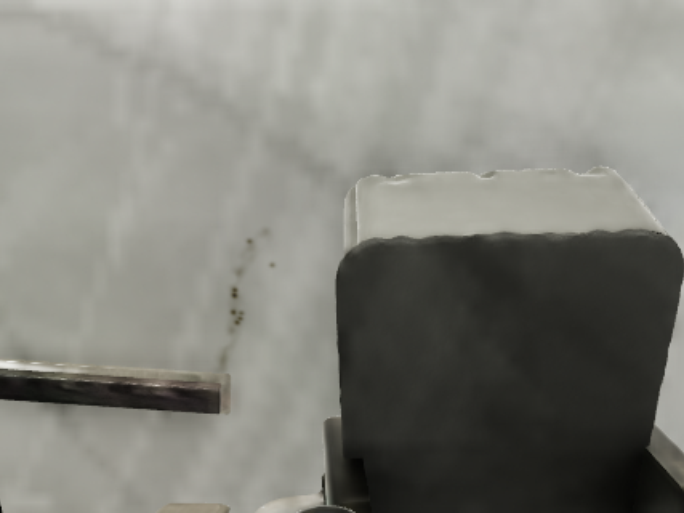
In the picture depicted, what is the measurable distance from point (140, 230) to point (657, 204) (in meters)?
0.117

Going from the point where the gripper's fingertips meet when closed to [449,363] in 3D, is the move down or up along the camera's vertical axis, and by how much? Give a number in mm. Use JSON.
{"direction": "up", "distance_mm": 21}

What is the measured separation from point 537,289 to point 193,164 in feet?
0.294

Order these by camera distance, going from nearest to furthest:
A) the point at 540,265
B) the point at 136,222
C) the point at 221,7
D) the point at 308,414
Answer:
the point at 540,265
the point at 221,7
the point at 136,222
the point at 308,414

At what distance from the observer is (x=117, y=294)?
20.0 centimetres

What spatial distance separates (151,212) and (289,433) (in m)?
0.069

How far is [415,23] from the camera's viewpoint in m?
0.171

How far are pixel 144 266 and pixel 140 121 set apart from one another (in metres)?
0.036

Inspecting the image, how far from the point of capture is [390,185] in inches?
5.52

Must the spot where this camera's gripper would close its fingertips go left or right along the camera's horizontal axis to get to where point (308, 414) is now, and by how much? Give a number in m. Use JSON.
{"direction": "left", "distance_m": 0.035}

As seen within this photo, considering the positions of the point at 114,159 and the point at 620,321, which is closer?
the point at 620,321

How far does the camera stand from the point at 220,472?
0.224 m

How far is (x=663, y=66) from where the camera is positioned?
174mm

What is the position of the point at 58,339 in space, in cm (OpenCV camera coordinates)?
(-7.0, 2.0, 20.6)

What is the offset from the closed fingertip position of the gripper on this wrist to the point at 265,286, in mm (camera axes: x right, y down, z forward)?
(-45, -31, 32)

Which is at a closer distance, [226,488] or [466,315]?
[466,315]

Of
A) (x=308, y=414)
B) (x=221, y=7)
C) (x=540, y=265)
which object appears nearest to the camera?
(x=540, y=265)

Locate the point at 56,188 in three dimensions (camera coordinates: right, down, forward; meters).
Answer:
(-0.064, -0.015, 0.188)

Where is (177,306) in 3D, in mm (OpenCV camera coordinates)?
(-40, 12, 201)

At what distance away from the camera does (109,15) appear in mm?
170

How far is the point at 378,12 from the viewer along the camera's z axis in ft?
0.557

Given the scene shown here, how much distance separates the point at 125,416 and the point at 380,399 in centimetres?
10.4

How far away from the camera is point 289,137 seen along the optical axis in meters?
0.182

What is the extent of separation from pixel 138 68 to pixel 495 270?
9.3 cm

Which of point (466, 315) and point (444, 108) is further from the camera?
point (444, 108)

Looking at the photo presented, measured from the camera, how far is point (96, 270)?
197 mm

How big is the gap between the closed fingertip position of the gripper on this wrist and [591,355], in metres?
0.043
